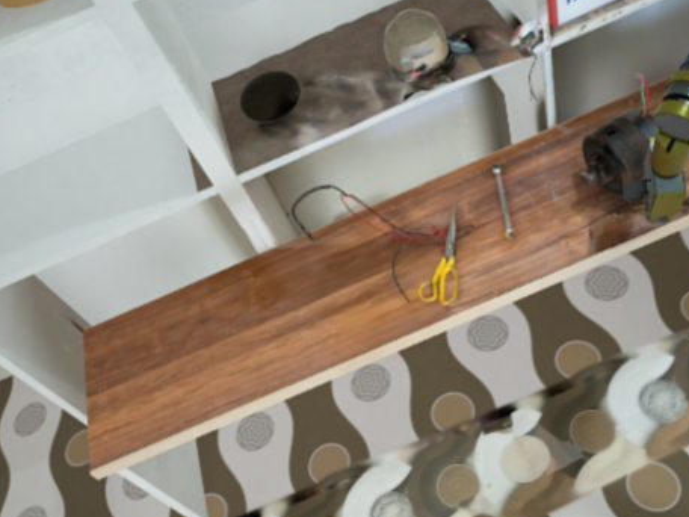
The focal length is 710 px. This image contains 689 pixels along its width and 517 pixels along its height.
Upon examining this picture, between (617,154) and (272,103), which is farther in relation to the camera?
(272,103)

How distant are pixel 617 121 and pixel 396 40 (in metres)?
0.411

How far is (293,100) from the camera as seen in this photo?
1.328 meters

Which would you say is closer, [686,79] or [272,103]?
[686,79]

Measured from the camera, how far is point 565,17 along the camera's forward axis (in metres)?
1.285

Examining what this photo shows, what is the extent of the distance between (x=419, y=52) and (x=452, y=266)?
0.388m

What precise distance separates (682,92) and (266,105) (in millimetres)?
727

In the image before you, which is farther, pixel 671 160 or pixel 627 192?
pixel 627 192

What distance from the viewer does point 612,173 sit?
4.038 ft

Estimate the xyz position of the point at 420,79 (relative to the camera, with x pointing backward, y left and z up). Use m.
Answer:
(-1.291, -0.139, 0.326)

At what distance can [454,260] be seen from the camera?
4.267ft

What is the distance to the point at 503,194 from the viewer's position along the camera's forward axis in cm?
135.1

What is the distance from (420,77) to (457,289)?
0.390m

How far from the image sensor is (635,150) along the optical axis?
46.88 inches

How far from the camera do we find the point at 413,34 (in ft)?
4.077

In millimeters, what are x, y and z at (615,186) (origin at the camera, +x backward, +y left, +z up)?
(-1251, -479, 127)

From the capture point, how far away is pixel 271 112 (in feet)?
4.328
